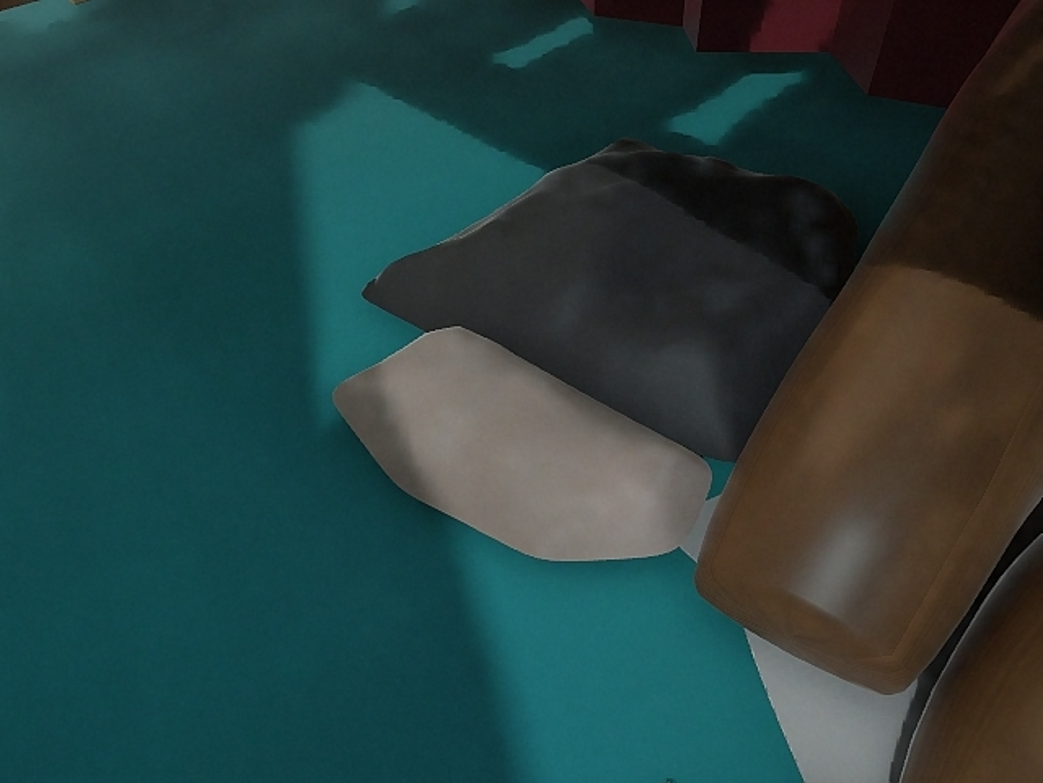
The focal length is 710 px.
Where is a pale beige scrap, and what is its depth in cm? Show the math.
Pixel: (510, 416)
Edge pixels: (365, 370), (680, 544)
Apparent size = sqrt((680 - 365)**2 + (544 - 370)**2) = 360 px
True size ~ 9.1 cm
Distance = focal length * true size / apparent size = 710 * 9.1 / 360 = 17.9 cm
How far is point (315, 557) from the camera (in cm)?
16.9
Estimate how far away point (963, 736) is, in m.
0.114
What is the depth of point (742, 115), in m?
0.308
